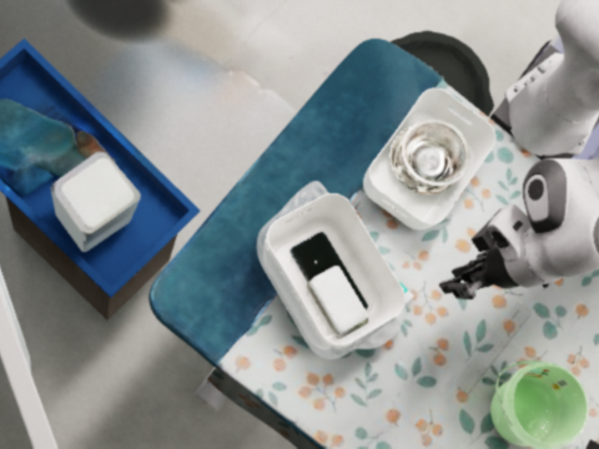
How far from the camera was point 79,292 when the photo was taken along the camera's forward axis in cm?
254.0

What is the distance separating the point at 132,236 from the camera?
7.320ft

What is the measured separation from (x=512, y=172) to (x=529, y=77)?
0.644ft

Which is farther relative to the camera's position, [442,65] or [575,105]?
[442,65]

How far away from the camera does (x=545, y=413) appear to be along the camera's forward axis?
1918 millimetres

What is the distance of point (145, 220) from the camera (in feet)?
7.367

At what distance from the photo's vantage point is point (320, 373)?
1.861m

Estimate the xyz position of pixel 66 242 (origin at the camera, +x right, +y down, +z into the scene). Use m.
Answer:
(-0.478, 0.037, 2.202)

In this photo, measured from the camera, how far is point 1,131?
2.205 m

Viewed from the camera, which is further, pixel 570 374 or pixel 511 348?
pixel 511 348

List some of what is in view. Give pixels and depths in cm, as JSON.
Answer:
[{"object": "white basin", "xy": [422, 205], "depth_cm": 198.3}, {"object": "white rectangular block", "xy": [337, 289], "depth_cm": 185.5}, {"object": "green plastic bucket", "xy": [549, 414], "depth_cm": 191.8}]

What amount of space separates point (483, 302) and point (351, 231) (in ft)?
0.939

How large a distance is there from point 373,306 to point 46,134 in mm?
805

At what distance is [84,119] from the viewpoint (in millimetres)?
2281

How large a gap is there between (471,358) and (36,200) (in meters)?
0.947

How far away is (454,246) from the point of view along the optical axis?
1974 millimetres

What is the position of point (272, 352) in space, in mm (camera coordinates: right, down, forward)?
(-47, 222, 1856)

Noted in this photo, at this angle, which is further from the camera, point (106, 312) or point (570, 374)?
point (106, 312)
